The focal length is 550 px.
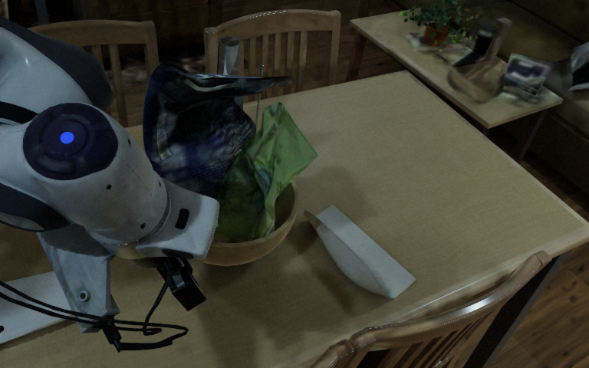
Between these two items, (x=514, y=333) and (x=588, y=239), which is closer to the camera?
(x=588, y=239)

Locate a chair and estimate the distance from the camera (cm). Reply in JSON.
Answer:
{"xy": [258, 25], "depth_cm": 167.8}

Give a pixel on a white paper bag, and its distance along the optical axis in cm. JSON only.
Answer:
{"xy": [365, 272], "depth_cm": 105.0}

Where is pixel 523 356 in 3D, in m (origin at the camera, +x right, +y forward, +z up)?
(0.806, 1.943, -0.609)

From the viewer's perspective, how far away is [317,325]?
1.013m

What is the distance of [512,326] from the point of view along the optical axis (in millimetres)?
1560

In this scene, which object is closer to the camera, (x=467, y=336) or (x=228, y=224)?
(x=228, y=224)

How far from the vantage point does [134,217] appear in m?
0.498

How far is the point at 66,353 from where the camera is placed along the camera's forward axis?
0.911 m

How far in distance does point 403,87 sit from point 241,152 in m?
0.806

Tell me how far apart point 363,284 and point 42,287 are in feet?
1.926

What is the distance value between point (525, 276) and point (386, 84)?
812 millimetres

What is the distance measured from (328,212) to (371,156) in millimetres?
249

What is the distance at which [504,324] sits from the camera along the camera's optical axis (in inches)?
61.86

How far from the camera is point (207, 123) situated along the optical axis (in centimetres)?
102.5

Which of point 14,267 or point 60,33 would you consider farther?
point 60,33

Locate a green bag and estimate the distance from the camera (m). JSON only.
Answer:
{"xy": [275, 143], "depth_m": 0.944}

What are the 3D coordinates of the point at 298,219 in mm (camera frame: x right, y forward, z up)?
(9, 1205, -78)

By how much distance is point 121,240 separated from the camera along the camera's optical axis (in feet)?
1.719

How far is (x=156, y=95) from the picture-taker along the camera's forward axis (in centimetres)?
89.9
